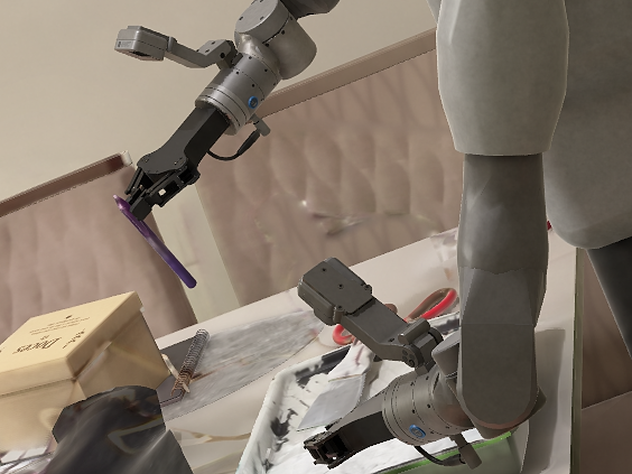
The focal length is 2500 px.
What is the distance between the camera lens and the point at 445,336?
260.8 centimetres

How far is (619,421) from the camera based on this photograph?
3.176 meters

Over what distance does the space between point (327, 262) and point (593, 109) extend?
0.412 meters

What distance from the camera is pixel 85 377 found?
2859mm

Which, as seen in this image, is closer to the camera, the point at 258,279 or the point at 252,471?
the point at 252,471

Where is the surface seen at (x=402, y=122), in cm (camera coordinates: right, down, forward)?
(11.4, -15.0, 327.8)

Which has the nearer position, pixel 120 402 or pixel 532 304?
pixel 532 304

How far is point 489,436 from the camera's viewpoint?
6.039 ft

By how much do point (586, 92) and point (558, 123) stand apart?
0.042 m

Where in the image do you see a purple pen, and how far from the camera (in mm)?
[160,251], 2636 mm

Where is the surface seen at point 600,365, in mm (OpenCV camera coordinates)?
(372, 169, 3271)

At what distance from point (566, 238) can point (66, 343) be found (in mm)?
771

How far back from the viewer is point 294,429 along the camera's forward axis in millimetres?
2554

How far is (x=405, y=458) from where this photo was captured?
7.716ft

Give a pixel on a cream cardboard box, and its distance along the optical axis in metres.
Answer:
(15, 415), 2.907 metres

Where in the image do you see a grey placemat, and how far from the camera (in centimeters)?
[281,341], 296.3 centimeters

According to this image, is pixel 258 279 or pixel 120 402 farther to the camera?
pixel 258 279

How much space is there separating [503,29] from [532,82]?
0.143 ft

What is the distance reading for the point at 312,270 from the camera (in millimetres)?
1953

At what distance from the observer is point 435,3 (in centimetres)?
222.9
